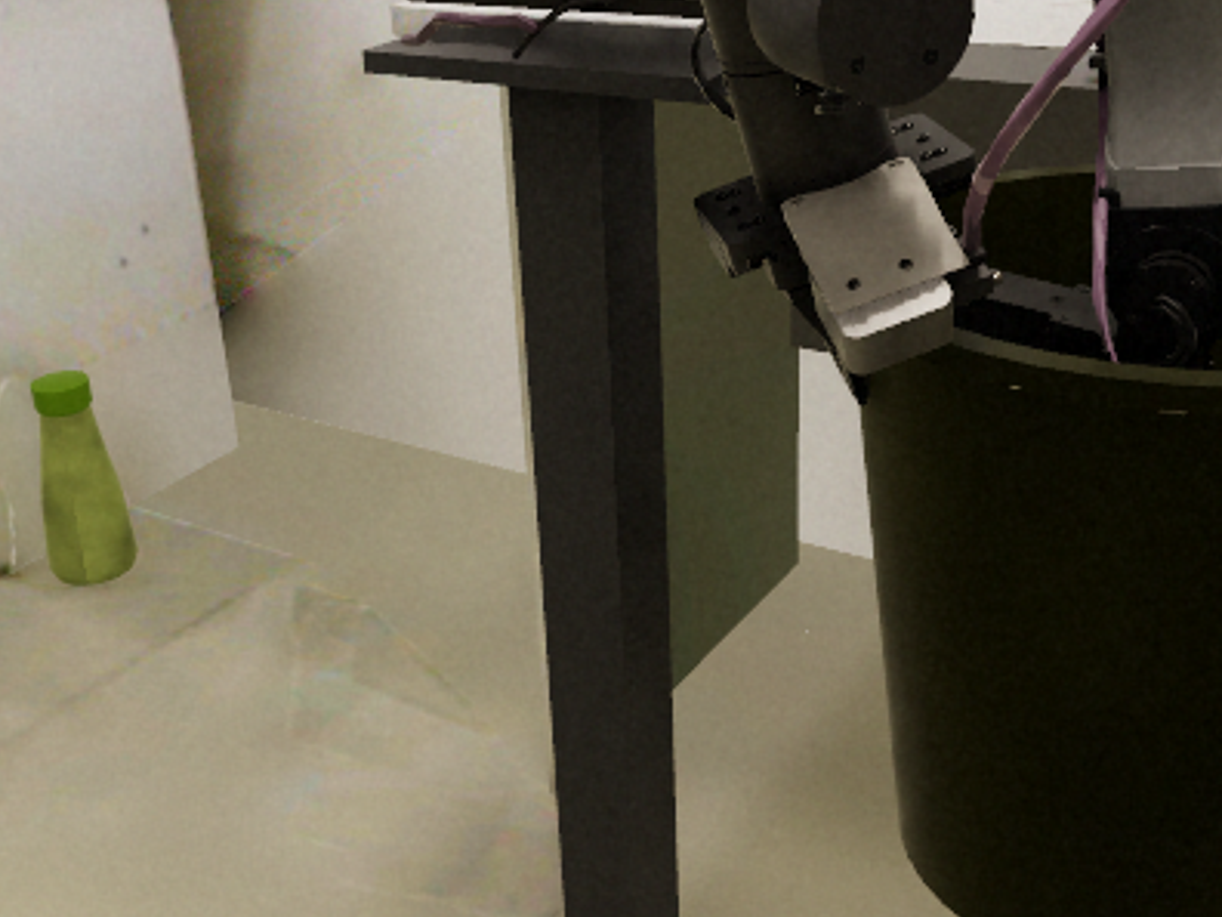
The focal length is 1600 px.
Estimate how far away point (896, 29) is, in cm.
52.1
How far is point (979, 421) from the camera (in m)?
0.613
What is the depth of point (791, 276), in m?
0.622
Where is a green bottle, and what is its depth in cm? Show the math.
Position in the image: (81, 480)
Edge pixels: (58, 417), (100, 583)
Span in pixels = √((100 - 58)² + (583 - 417)²) = 171 px
Actual span ≈ 20.3 cm
Distance = focal length × actual span / span in pixels = 1600 × 20.3 / 171 = 189.9 cm
